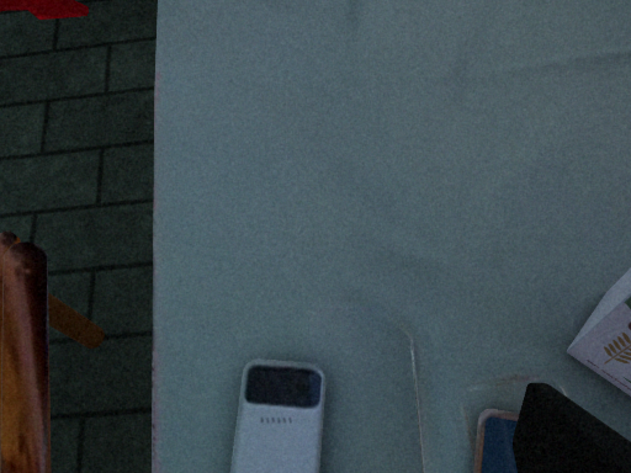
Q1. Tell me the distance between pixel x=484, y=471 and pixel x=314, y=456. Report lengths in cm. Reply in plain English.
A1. ~13 cm

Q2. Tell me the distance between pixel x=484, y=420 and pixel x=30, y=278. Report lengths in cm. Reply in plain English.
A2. ~57 cm

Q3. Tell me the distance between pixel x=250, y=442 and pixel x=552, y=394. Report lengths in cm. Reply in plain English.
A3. ~49 cm

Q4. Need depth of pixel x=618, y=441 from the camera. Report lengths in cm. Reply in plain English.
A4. 9 cm from the camera.

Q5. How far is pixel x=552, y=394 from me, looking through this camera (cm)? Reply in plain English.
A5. Somewhere near 11 cm.

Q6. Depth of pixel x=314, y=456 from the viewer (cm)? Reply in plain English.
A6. I'd estimate 56 cm.

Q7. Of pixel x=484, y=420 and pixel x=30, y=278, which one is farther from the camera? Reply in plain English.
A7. Pixel x=30, y=278 is further away.

